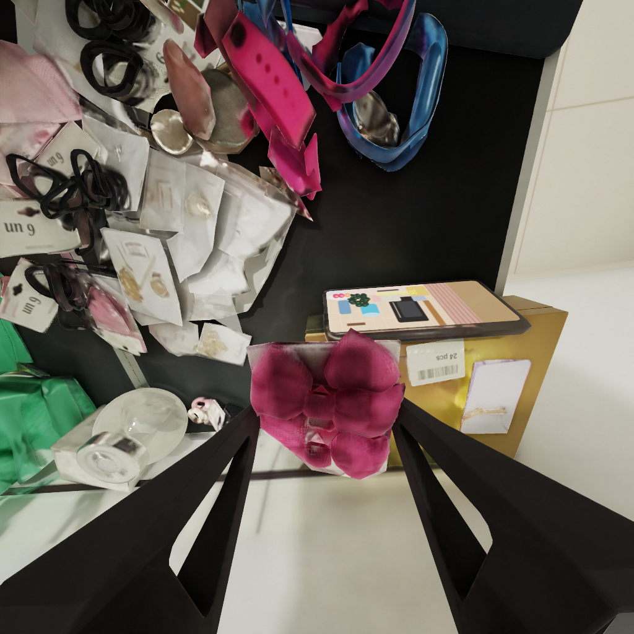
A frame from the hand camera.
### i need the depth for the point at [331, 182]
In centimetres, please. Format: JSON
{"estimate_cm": 18.1}

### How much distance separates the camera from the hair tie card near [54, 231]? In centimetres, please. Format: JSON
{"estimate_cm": 16.9}

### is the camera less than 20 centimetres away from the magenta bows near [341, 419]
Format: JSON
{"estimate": true}

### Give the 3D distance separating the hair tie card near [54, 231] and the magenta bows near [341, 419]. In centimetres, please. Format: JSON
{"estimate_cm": 27.3}

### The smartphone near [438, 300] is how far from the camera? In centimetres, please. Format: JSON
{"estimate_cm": 18.5}

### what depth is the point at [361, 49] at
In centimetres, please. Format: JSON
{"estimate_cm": 13.8}

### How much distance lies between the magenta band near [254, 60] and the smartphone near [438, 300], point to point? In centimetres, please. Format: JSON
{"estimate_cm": 20.6}

